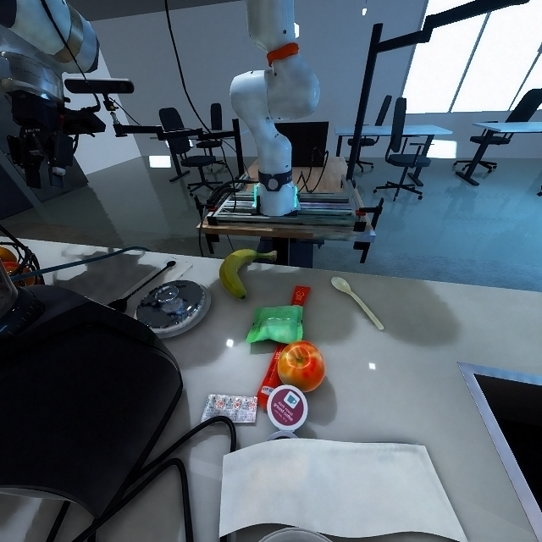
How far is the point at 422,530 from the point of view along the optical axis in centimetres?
20.5

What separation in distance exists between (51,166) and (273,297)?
1.754 ft

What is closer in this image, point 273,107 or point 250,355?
point 250,355

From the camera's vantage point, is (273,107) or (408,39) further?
(408,39)

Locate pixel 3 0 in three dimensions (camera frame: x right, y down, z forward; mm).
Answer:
(-391, -396, 310)

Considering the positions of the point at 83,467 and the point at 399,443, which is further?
the point at 399,443

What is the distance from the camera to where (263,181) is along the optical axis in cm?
70.7

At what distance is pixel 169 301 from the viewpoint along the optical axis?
41.7cm

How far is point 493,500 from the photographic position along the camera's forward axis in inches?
8.96

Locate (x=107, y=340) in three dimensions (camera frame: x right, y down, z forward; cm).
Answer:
(-14.7, 6.3, 19.0)

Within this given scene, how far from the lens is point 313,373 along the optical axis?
11.06 inches

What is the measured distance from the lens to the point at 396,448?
0.25 metres

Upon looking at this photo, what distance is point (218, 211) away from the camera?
822 millimetres

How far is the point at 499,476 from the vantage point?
241mm

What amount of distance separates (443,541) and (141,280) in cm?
62.9

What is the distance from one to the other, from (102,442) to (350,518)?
0.24 m

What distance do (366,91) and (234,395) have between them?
1.12 m
